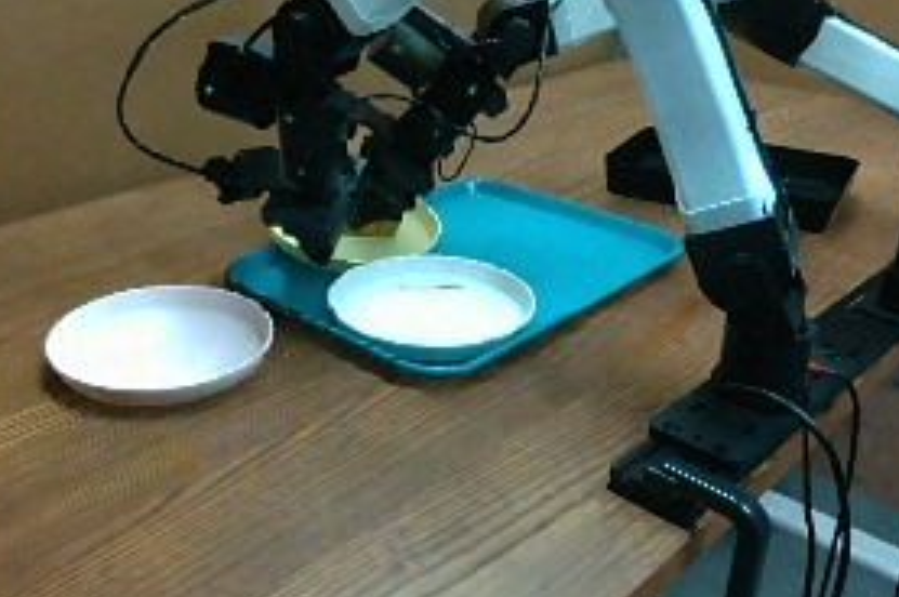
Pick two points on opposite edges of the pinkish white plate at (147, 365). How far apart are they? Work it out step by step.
Physical size ≈ 18.2 cm
Edge pixels: (46, 345), (268, 345)
Size in pixels = 268 - 46 = 222 px
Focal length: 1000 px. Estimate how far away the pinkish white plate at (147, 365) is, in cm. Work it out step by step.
Depth = focal length × physical size / size in pixels = 1000 × 18.2 / 222 = 82.0 cm
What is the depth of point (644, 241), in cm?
106.9
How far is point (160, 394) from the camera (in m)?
0.753
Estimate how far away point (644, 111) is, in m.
1.577
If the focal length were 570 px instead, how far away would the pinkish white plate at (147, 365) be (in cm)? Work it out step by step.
Depth = focal length × physical size / size in pixels = 570 × 18.2 / 222 = 46.7 cm
